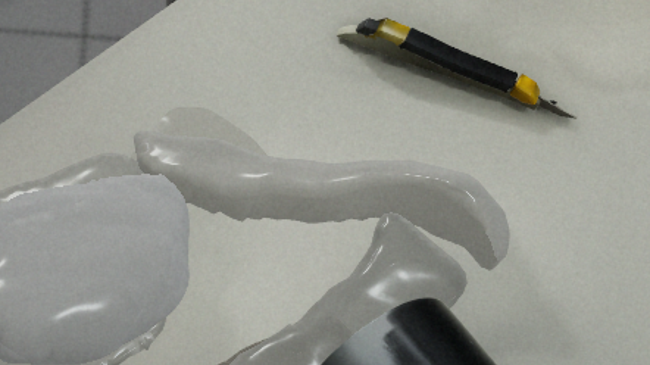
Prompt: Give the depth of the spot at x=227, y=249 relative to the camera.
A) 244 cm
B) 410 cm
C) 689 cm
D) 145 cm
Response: A

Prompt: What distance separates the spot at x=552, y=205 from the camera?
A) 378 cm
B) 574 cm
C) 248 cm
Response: C

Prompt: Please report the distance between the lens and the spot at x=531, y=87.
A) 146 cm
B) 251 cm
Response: B

